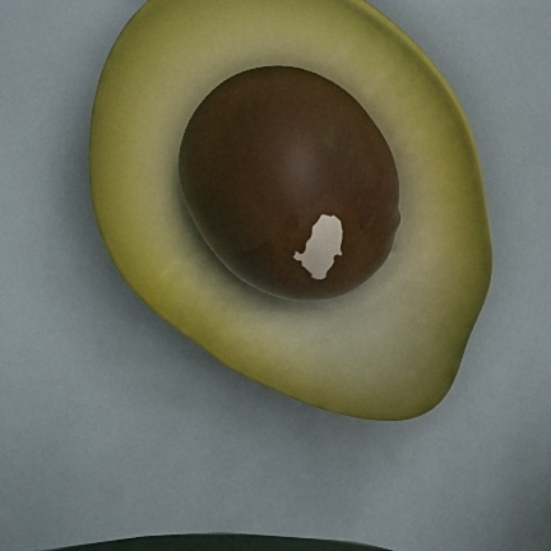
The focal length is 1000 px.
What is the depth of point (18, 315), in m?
0.22
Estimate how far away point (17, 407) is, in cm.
22.9
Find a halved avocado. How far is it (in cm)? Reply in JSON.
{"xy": [258, 202], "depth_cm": 14.9}
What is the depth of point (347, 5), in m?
0.15
